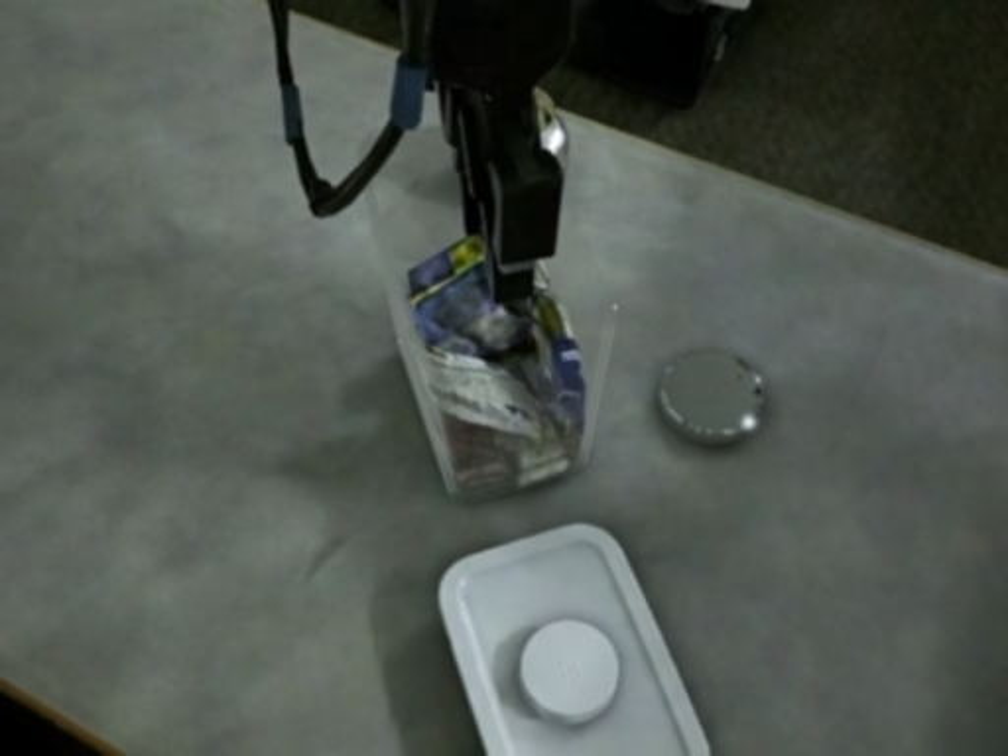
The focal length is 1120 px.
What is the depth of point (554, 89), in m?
1.54
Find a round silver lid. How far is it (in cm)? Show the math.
Location: (723, 384)
Endpoints: (660, 396), (763, 396)
Size in the image = 763 − 660 = 103 px
Physical size ≈ 6.4 cm
Distance from the camera = focal length × physical size / size in the image = 1120 × 6.4 / 103 = 69.6 cm
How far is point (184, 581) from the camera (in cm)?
64.6
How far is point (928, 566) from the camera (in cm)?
64.9
